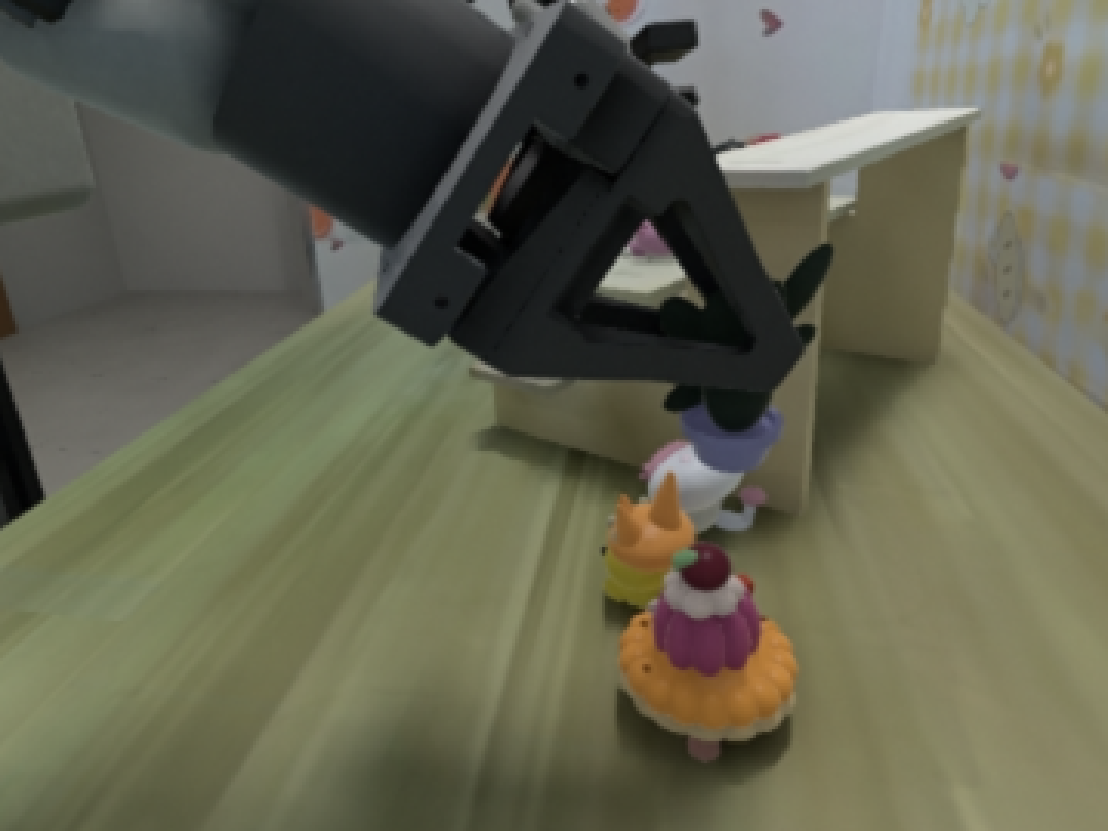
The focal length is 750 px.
> Tell me the width of the figurine at [711, 668] in the real world. Tell me briefly.
The width across the figurine at [711, 668] works out to 4.9 centimetres.
> Estimate the camera's range to the figurine at [711, 668]. Tell me briefly.
The camera is separated from the figurine at [711, 668] by 23.2 centimetres.
